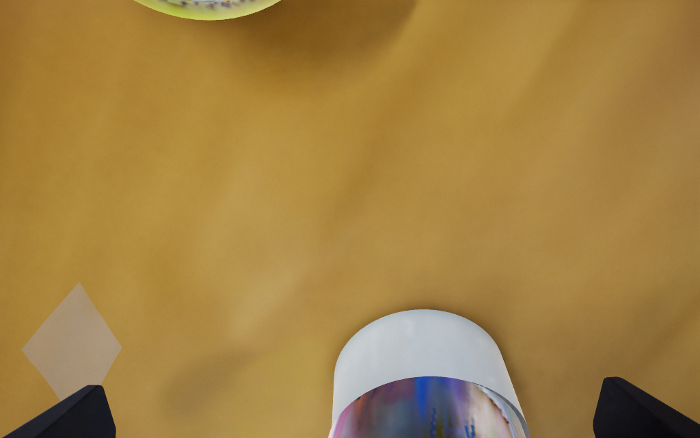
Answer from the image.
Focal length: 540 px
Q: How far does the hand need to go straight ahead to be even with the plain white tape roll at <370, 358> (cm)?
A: Approximately 10.0 cm.
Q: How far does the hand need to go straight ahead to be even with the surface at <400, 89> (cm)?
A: Approximately 12.6 cm.
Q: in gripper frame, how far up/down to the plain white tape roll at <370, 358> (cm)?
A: 7.7 cm down.
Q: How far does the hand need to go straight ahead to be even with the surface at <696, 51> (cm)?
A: Approximately 12.6 cm.
